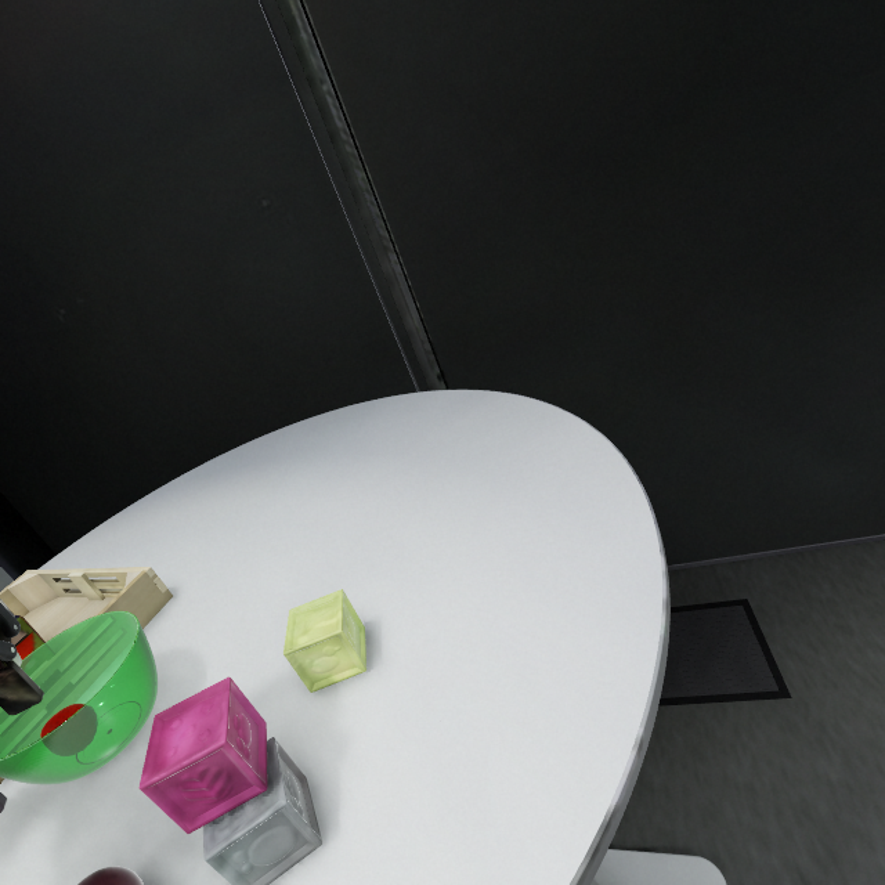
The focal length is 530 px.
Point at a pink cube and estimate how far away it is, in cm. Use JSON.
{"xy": [194, 736], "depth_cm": 32.8}
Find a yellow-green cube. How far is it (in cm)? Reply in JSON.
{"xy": [333, 636], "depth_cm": 44.0}
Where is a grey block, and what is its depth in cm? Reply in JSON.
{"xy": [267, 835], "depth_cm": 32.9}
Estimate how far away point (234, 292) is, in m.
1.14
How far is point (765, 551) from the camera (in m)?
1.30
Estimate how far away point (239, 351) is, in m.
1.21
